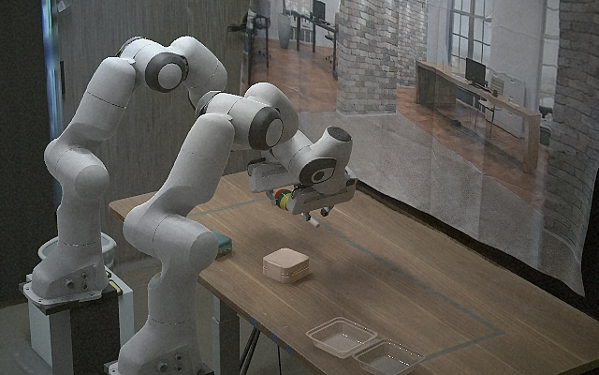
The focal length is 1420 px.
**Question:** Please check if the rounded square box @ (286, 260)'s width goes beyond 0.6 feet.
(A) Yes
(B) No
**Answer:** (B) No

